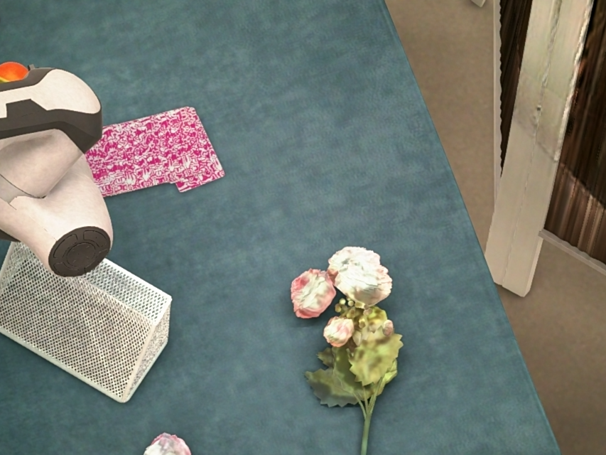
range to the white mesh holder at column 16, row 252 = 3.3 m
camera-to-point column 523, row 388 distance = 3.3 m
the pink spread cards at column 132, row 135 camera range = 3.5 m
